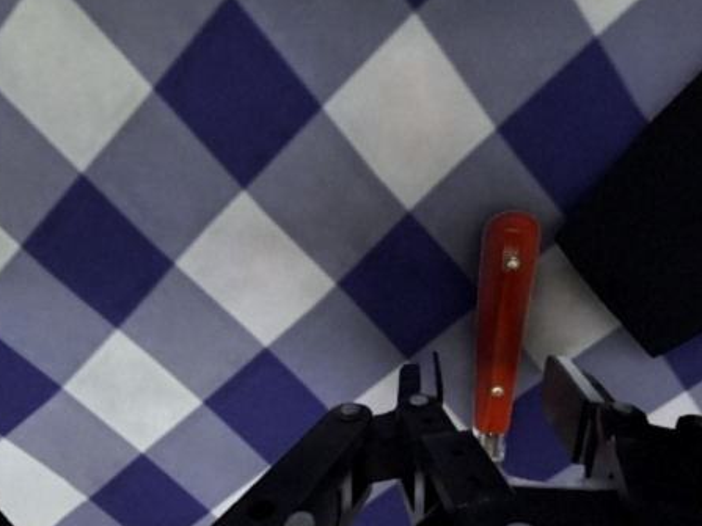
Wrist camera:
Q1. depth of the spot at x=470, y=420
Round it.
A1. 18 cm or so.

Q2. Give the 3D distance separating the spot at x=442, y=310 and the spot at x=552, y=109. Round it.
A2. That's roughly 8 cm.

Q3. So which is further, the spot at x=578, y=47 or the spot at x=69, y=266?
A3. That would be the spot at x=69, y=266.

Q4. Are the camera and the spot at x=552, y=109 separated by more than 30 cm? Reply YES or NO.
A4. NO.

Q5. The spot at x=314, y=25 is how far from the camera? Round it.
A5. It's about 16 cm away.

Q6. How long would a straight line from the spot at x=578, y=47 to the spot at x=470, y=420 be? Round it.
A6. They're about 14 cm apart.

